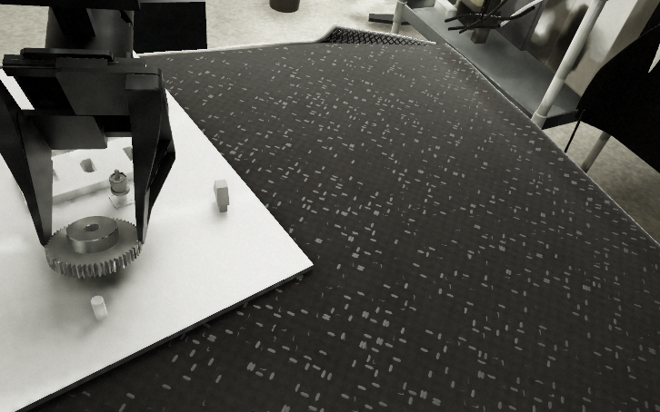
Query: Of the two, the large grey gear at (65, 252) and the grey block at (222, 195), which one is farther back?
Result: The grey block
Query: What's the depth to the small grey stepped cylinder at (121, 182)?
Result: 409 mm
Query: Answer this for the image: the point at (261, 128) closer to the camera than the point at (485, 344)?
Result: No
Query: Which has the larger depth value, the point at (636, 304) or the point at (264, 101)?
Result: The point at (264, 101)
